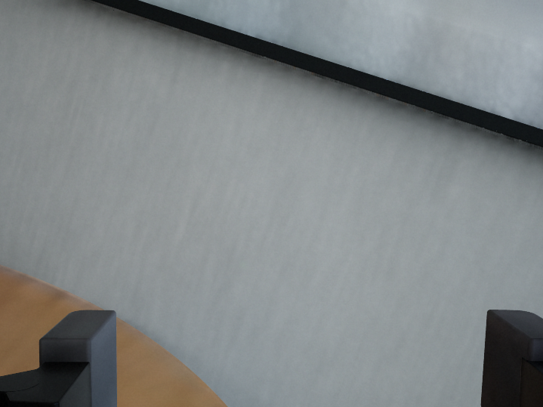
Query: If I want the fingers aimed exactly at the surface at (185, 189), how do I shift them without going forward? I need it in millimetres.
Result: Left: 65 mm / up: 4 mm.
Query: Say whether the surface at (481, 174) is less than 500 mm from the pincer tips.
Result: Yes.
Query: Report fingertip-to-surface at (316, 226) range. I need it in millimetres.
Result: 384 mm.
Query: From the fingertips, how far forward (along the gripper axis) is the surface at (185, 189)? I need it in millimetres.
Result: 408 mm.
